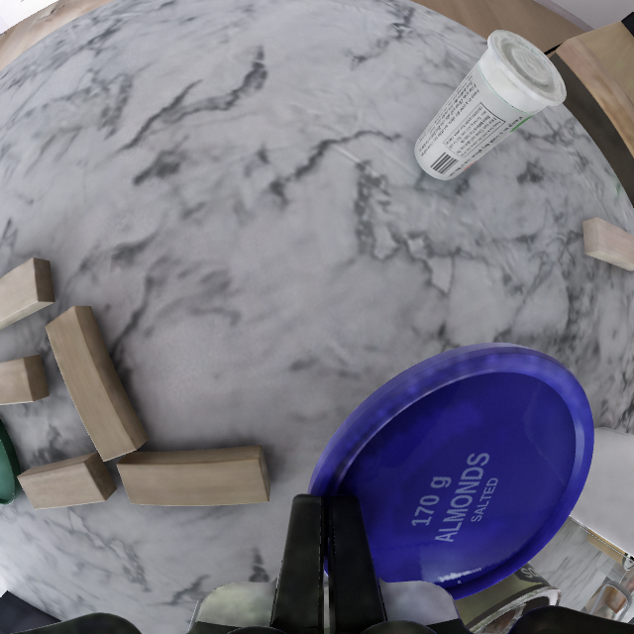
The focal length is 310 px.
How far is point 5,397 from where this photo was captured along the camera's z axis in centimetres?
11.3

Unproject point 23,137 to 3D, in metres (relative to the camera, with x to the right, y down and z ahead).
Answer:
(-0.211, -0.129, 0.125)

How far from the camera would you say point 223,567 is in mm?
141

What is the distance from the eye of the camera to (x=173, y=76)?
0.443 feet

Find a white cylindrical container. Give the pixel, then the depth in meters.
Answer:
(451, 132), 0.110 meters

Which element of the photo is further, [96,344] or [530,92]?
[96,344]

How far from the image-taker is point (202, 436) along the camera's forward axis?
0.140 m

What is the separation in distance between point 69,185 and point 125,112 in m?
0.055

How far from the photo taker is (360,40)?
5.68 inches

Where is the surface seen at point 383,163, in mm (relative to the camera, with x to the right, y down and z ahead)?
(35, -79, 146)

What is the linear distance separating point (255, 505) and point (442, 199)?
0.626 ft

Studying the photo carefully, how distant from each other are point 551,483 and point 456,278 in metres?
0.110

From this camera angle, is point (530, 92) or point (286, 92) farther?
point (286, 92)

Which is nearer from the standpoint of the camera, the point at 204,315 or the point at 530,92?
the point at 530,92

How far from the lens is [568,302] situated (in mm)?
158

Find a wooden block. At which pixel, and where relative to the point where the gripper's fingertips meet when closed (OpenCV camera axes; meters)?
(48, 479), offset (-0.159, 0.045, 0.051)

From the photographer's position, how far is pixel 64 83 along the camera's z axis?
12.7 cm

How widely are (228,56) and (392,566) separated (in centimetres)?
25.1

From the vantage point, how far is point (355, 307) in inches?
5.72
